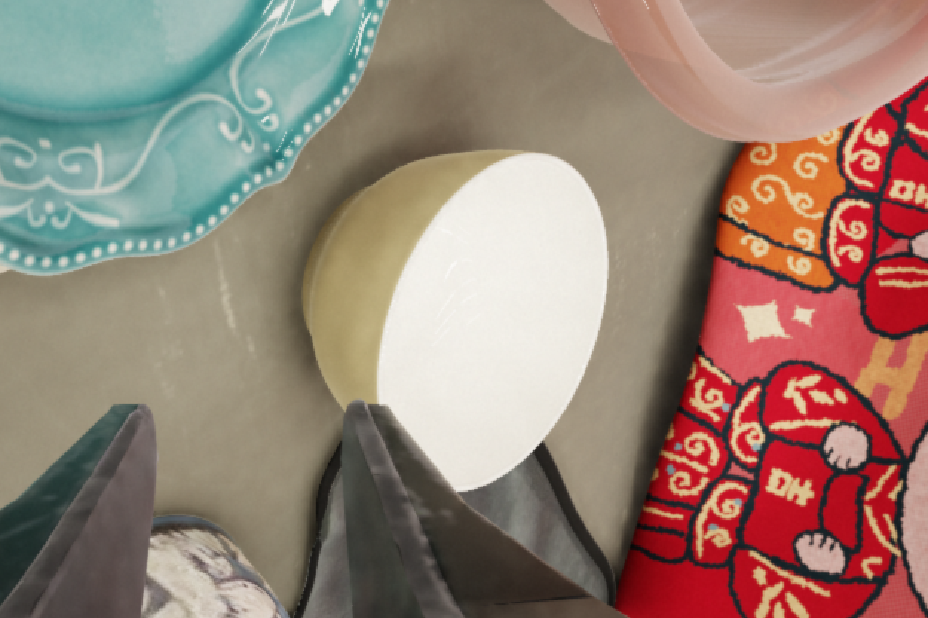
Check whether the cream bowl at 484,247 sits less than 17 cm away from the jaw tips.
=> no
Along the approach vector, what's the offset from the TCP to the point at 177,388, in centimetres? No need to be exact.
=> 13 cm
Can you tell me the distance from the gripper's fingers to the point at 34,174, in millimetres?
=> 142 mm
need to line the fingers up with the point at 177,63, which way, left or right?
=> left
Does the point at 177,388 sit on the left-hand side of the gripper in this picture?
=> yes
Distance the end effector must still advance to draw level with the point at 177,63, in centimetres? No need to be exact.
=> 16 cm
